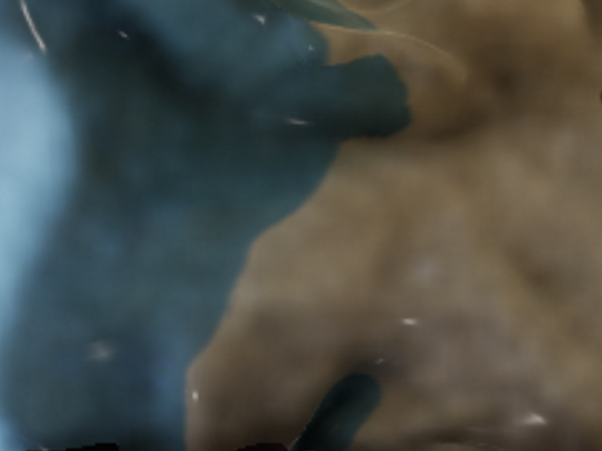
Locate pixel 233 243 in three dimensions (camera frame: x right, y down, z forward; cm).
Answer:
(-1.0, 0.3, 10.7)

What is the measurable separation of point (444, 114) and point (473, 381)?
0.04 metres

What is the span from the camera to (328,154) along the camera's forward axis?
0.380ft

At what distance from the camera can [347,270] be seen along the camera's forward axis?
10.6 cm

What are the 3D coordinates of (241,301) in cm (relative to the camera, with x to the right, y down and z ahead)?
(-0.9, 1.1, 10.2)

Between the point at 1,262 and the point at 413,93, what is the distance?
0.234 feet

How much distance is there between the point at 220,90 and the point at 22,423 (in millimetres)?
62

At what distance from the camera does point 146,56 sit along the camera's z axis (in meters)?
0.12

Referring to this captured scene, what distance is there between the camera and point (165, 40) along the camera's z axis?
0.12m

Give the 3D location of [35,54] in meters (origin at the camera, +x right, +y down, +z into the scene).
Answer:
(-0.045, -0.029, 0.120)

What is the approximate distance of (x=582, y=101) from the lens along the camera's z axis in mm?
124

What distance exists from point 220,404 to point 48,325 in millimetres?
30

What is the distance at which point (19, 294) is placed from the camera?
109mm

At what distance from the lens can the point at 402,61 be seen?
0.367ft

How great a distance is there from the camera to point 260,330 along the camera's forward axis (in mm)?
102

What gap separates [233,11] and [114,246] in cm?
4.0

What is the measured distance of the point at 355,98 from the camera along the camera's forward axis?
11.5 centimetres
